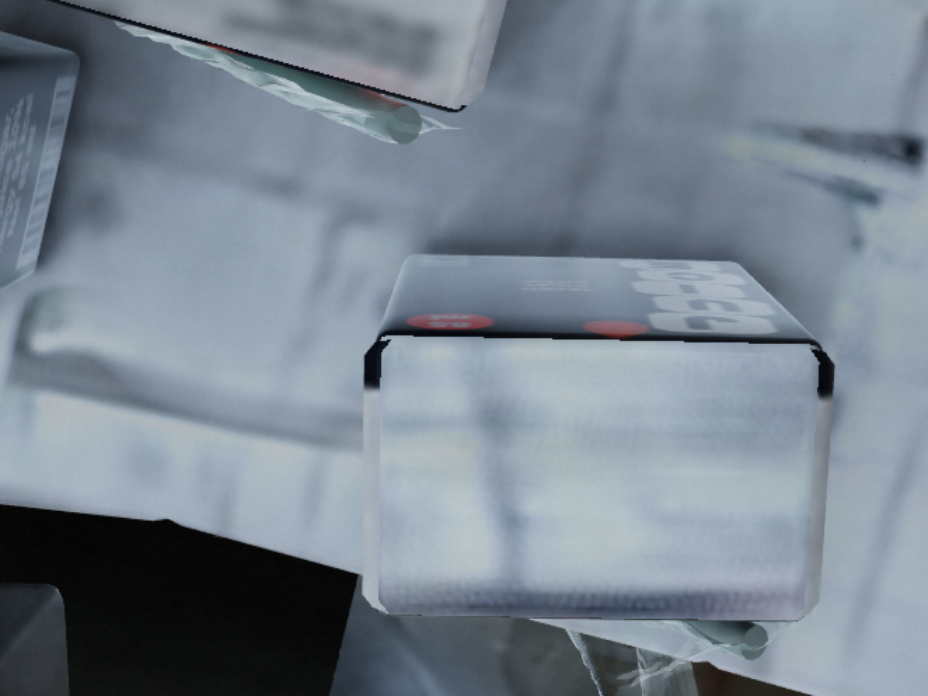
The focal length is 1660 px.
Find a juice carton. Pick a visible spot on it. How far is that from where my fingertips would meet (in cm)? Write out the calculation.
Where the fingertips would meet: at (593, 671), depth ≈ 11.2 cm
Juice carton: at (506, 379), depth ≈ 17.4 cm
Forward = object depth - fingertip depth = 17.4 - 11.2 = 6.2 cm
Right of the fingertips ≈ -0.7 cm
Down from the fingertips ≈ -1.9 cm
Distance = √(forward² + right² + down²) = √(6.2² + (-0.7)² + (-1.9)²) = 6.5 cm
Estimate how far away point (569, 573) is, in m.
0.178
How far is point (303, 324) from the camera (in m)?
0.233
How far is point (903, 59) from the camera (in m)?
0.228
